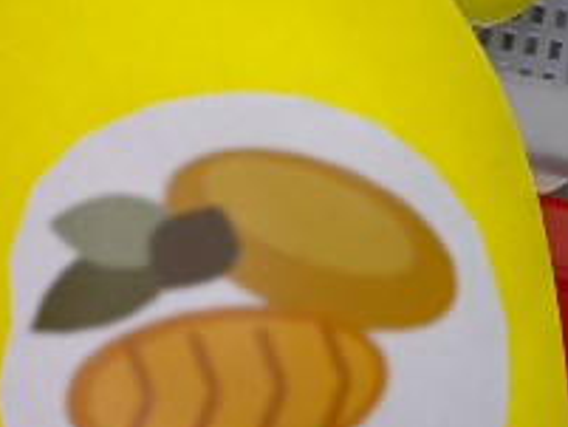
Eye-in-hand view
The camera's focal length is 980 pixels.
Question: What is the distance between the camera and the surface at (377, 139)? I need it in meters.
Answer: 0.079 meters

Question: Estimate the distance that separates the surface at (453, 258) and the surface at (49, 400). I need it in meters.
Answer: 0.034 meters

Question: From the surface at (371, 137), how far is the surface at (408, 83)? I need it in meters.
Answer: 0.008 meters

Question: I'd like the distance from the camera to the surface at (408, 83). I need it in meters.
Answer: 0.084 meters

Question: What's the length of the vector from the surface at (170, 128) to the surface at (377, 139)? I need it in meters.
Answer: 0.017 meters

Question: The surface at (170, 128) is less than 0.04 meters from camera, true?
Answer: no

Question: Tell me the distance from the viewpoint to the surface at (49, 400). I need it in meters.
Answer: 0.076 meters

